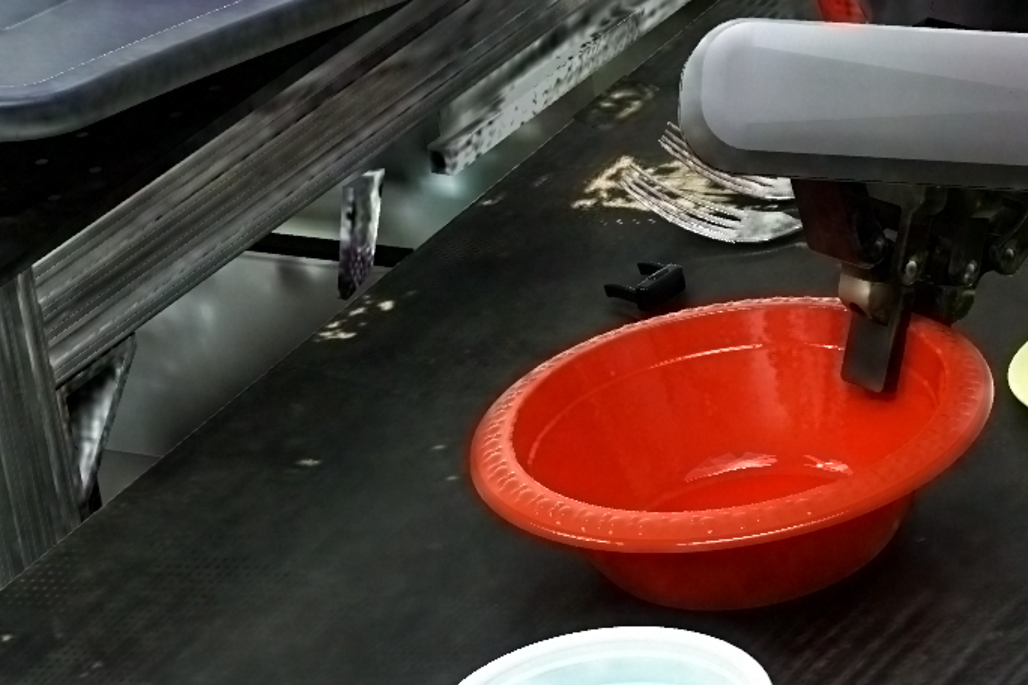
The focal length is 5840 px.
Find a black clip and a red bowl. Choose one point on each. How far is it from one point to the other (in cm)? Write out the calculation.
Black clip: at (663, 283), depth ~ 215.1 cm
Red bowl: at (743, 425), depth ~ 201.9 cm
Gap in the image plane ~ 5.9 cm
Depth gap = 215.1 - 201.9 = 13.2 cm
Total distance = sqrt(gap in the image plane**2 + depth gap**2) = sqrt(5.9**2 + 13.2**2) = 14.5 cm
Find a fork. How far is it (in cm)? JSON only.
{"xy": [750, 220], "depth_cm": 220.2}
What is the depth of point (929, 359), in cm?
196.5
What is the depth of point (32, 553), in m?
2.131
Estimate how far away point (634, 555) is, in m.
1.917
